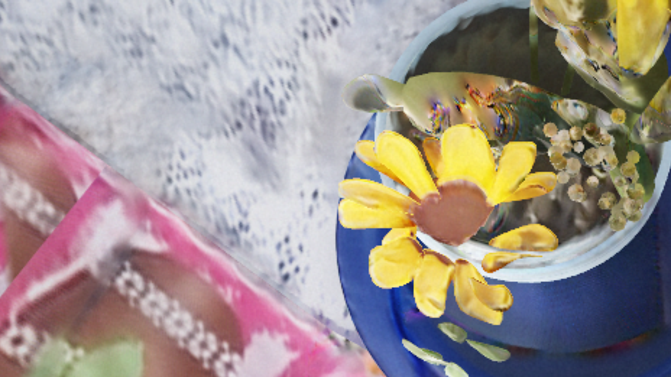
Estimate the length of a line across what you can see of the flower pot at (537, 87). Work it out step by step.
Actual span ≈ 12.8 cm
Edges: (443, 14), (617, 252)
Span in pixels = √((617 − 443)² + (252 − 14)²) = 295 px
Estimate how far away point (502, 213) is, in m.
0.857
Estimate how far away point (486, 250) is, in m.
0.864
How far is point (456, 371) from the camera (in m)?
0.828
